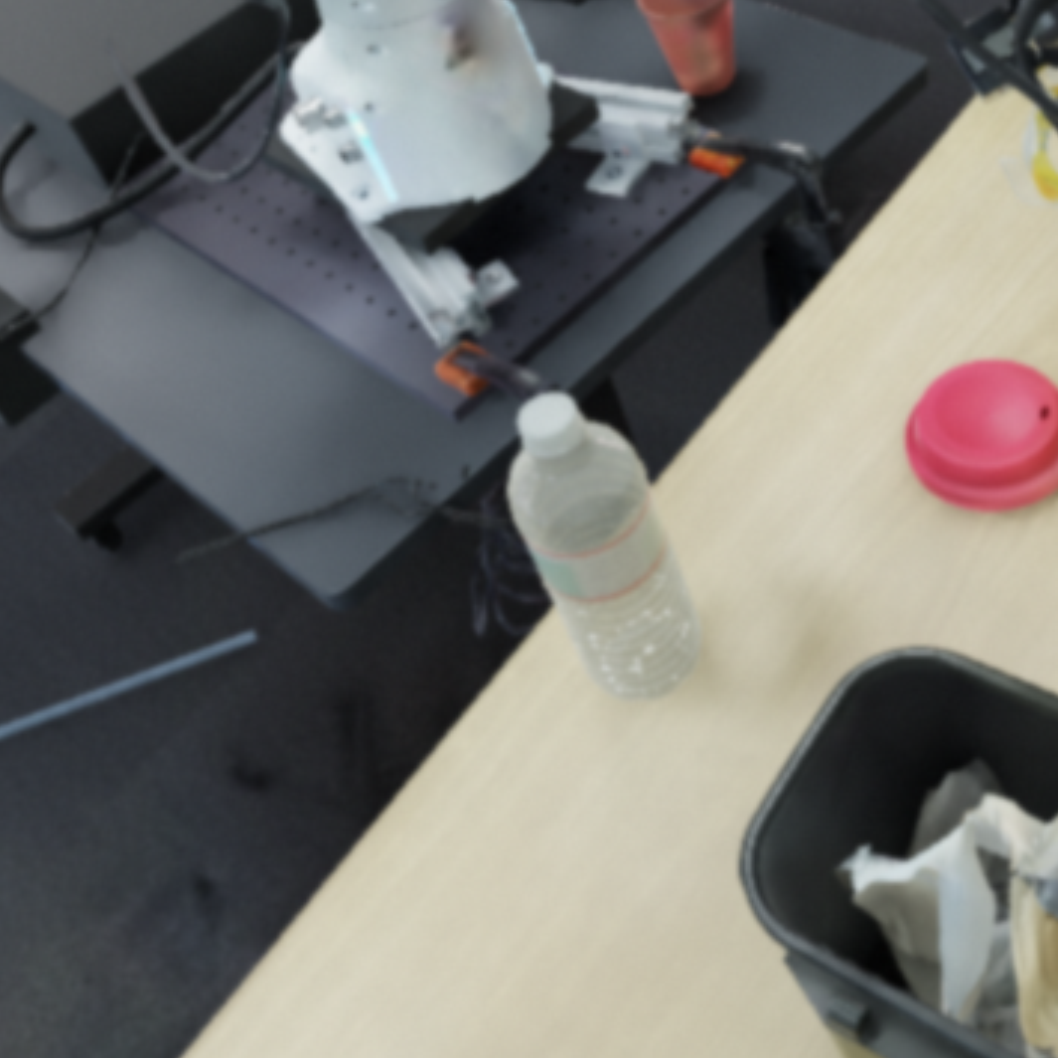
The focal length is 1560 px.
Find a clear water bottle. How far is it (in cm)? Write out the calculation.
Location: (591, 517)
Edge pixels: (545, 589), (669, 542)
Size in pixels = √((669 - 545)² + (589 - 542)²) = 133 px
Real size ≈ 6.2 cm
Distance from the camera = focal length · real size / size in pixels = 1560 · 6.2 / 133 = 72.7 cm
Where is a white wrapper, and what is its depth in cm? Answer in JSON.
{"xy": [931, 901], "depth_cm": 57.1}
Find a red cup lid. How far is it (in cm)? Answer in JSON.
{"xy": [1002, 457], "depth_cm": 82.4}
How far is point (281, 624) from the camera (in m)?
1.951
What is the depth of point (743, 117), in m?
1.199
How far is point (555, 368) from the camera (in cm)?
104.7
